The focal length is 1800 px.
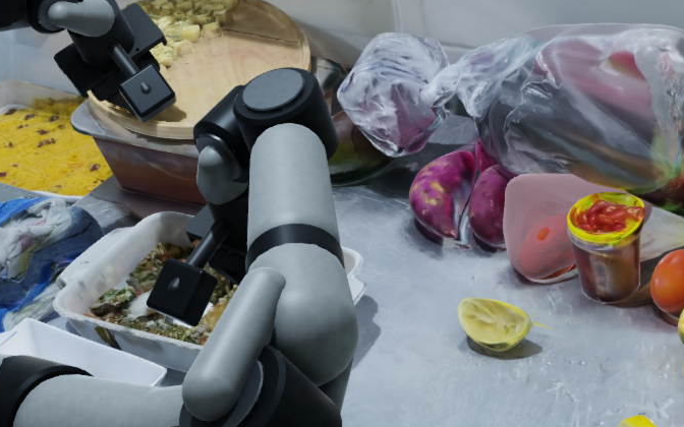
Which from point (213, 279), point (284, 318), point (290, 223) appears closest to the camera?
point (284, 318)

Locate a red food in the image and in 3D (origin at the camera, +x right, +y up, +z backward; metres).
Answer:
(628, 216), at (0.267, -0.002, -1.673)

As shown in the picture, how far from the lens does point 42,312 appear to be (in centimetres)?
182.6

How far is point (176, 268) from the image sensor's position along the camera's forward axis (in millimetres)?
1369

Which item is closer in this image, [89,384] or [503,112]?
[89,384]

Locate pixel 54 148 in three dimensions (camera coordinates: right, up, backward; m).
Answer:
(-0.364, 0.082, -2.276)

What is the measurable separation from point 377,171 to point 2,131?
24.19 inches

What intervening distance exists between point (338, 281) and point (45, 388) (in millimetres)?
217

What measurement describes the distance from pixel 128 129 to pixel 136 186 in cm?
9.8

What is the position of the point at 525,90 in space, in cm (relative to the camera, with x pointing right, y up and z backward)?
(17.7, 11.8, -173.3)

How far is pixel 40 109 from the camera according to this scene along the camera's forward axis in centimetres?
239.5

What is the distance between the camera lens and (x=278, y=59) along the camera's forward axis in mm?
1948

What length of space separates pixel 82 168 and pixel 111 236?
0.394 metres

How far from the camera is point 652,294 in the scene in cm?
166.9

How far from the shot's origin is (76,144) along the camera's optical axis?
2.281m

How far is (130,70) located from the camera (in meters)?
1.750

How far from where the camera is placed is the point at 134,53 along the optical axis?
178.8 centimetres

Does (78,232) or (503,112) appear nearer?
(503,112)
